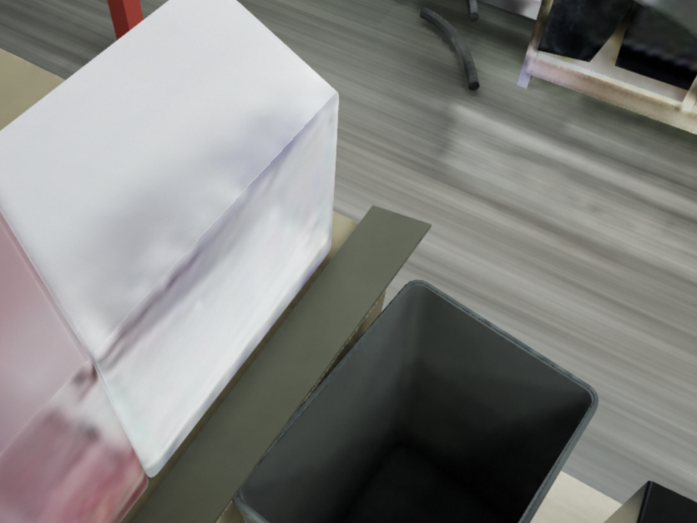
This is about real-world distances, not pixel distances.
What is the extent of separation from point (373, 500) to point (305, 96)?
0.567 meters

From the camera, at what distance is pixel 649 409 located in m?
2.013

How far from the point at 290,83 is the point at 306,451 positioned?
361mm

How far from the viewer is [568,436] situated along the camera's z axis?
29.90 inches

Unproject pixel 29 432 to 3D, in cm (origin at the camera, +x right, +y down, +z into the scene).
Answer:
(-18.5, 9.9, 41.0)

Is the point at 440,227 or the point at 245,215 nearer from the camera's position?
the point at 245,215

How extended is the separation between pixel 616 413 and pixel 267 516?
5.023ft

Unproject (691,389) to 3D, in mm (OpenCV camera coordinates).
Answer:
(960, 359, 2058)

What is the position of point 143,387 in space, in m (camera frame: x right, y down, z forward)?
(-0.148, 0.091, 0.514)

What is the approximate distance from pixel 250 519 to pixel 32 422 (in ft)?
0.851

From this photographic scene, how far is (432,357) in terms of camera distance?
0.835 m

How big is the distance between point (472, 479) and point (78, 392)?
624 mm

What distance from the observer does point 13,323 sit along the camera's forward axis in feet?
1.465

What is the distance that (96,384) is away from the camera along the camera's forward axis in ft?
1.487

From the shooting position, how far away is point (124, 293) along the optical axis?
0.465 metres

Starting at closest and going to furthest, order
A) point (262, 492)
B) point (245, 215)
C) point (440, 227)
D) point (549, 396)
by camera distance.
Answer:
point (245, 215)
point (262, 492)
point (549, 396)
point (440, 227)

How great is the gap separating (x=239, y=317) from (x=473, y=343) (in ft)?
0.909

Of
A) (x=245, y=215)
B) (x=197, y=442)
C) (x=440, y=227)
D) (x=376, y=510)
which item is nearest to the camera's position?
(x=245, y=215)

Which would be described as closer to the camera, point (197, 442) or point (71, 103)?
point (71, 103)

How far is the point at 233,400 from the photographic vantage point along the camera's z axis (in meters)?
0.655

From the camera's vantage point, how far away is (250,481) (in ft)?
2.107

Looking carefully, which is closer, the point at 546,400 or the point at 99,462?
the point at 99,462

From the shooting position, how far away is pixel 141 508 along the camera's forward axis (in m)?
0.602
